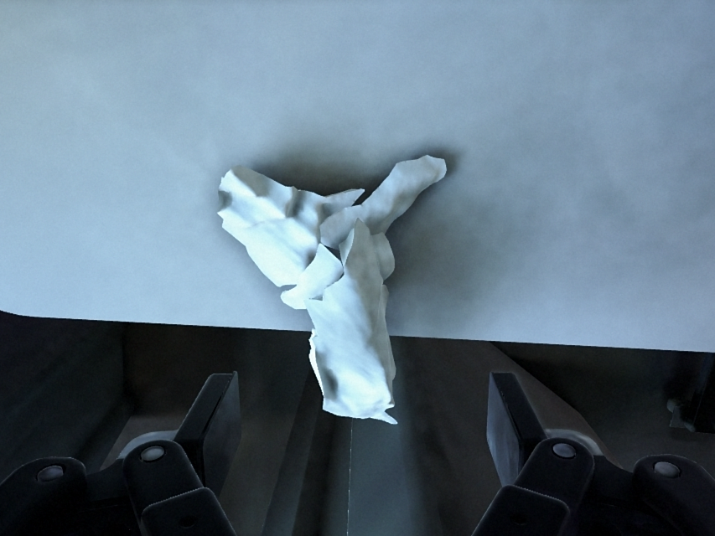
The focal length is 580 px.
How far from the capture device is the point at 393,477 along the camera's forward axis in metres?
0.375

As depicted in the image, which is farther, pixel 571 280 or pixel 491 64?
pixel 571 280

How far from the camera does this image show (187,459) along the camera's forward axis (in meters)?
0.119

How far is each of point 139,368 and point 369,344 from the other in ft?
2.680

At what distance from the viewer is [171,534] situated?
9.2 cm

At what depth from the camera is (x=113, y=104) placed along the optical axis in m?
0.195

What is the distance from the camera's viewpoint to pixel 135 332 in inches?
35.05

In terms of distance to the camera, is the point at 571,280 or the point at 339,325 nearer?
the point at 339,325

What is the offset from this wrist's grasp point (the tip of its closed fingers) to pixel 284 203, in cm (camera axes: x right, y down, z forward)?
(-2.5, -5.6, 0.9)

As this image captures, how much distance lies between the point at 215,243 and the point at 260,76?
0.196 feet

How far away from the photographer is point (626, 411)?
923 millimetres

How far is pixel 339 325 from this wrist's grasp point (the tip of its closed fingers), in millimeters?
22

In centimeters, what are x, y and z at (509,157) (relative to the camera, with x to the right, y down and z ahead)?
(5.3, -3.9, 20.0)

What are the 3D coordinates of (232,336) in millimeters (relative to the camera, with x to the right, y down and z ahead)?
(-190, 104, 891)

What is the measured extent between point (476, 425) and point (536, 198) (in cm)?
31.6

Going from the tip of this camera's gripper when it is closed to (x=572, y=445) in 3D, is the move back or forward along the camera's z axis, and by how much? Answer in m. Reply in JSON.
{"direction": "back", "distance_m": 0.054}

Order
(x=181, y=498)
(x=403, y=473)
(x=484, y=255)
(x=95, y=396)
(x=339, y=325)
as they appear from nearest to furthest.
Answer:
(x=181, y=498)
(x=339, y=325)
(x=484, y=255)
(x=403, y=473)
(x=95, y=396)

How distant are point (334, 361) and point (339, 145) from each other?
0.240 ft

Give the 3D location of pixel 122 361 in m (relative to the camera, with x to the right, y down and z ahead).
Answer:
(-0.357, 0.142, 0.897)

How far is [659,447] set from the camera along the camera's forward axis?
3.090ft

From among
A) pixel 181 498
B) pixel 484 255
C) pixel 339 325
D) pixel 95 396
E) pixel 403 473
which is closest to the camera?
pixel 181 498

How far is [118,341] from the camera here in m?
0.871

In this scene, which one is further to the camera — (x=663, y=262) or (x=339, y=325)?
(x=663, y=262)

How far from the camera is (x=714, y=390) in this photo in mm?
831

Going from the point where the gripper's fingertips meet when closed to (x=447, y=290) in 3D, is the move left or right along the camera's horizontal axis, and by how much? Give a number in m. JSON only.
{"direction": "right", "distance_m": 0.031}

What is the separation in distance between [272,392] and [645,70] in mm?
805

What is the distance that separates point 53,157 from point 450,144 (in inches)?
5.32
